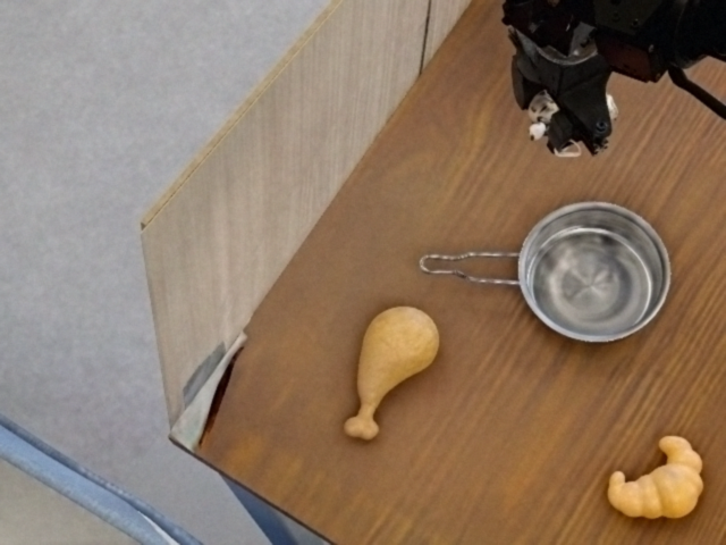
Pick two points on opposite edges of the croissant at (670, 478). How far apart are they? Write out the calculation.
Actual size ≈ 6.0 cm
Edges: (623, 513), (699, 458)
Apparent size = sqrt((699 - 623)^2 + (513 - 458)^2) = 94 px
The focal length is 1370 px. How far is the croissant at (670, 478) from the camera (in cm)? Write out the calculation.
Depth = focal length * actual size / apparent size = 1370 * 6.0 / 94 = 87.4 cm
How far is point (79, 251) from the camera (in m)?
1.76
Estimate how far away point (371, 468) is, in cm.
89.8
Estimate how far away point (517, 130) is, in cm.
98.1
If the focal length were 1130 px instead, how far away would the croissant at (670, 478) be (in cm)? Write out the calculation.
Depth = focal length * actual size / apparent size = 1130 * 6.0 / 94 = 72.1 cm
